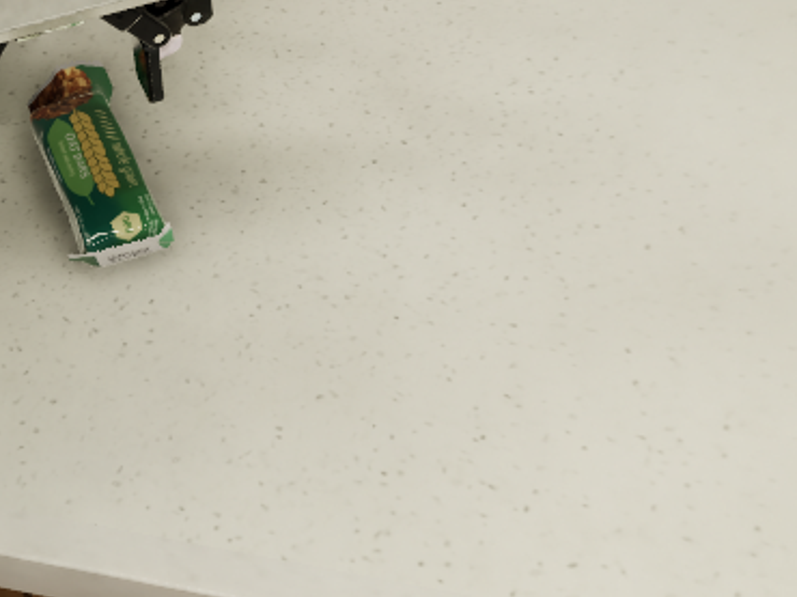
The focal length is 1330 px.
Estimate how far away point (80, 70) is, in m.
0.69
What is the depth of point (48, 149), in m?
0.65
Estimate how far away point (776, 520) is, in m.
0.54
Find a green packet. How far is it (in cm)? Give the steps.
Position in the image: (78, 136)
Edges: (49, 175), (131, 151)
Apparent size = sqrt((131 - 49)^2 + (175 - 151)^2) = 85 px
Physical size ≈ 4.3 cm
Distance from the camera = focal length * physical size / apparent size = 1330 * 4.3 / 85 = 67.3 cm
